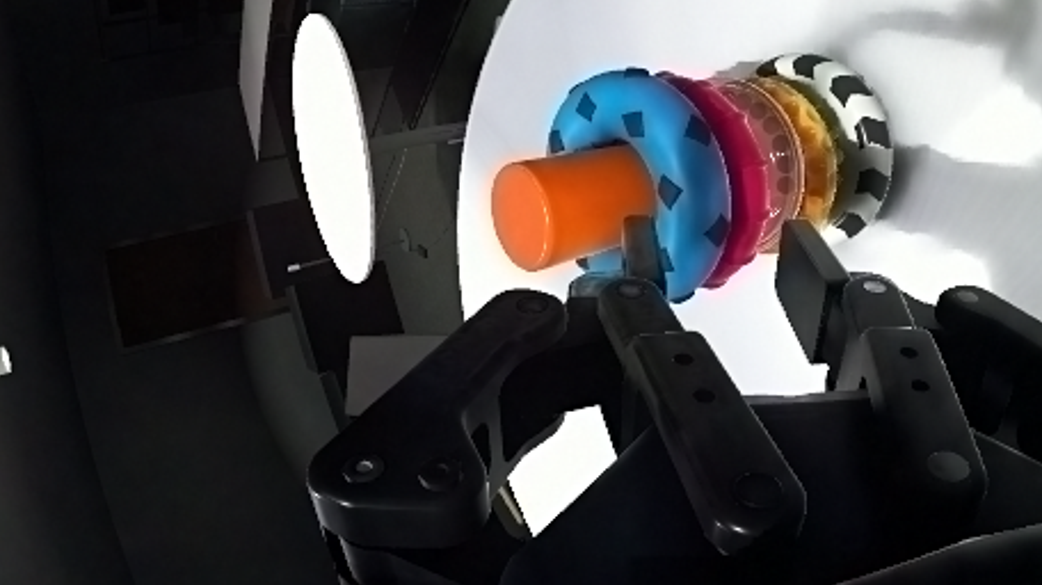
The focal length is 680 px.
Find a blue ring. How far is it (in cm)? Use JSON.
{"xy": [597, 108], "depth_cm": 25.6}
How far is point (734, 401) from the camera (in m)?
0.086
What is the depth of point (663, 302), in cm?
11.9
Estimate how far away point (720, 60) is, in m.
0.401
